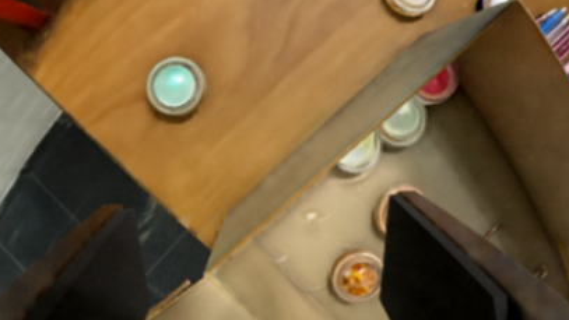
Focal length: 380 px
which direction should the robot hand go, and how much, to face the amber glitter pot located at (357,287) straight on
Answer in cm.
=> 7.2 centimetres to the right and 10.1 centimetres down in the gripper frame.
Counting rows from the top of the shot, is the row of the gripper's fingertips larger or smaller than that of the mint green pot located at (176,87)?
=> The row number is larger for the gripper's fingertips.
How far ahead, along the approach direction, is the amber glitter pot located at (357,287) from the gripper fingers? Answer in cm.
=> 15.4 centimetres or so.
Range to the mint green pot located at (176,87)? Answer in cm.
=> Looks like 23.0 centimetres.
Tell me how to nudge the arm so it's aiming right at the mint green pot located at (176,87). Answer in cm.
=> Slide 4.9 centimetres to the left and 3.0 centimetres up.
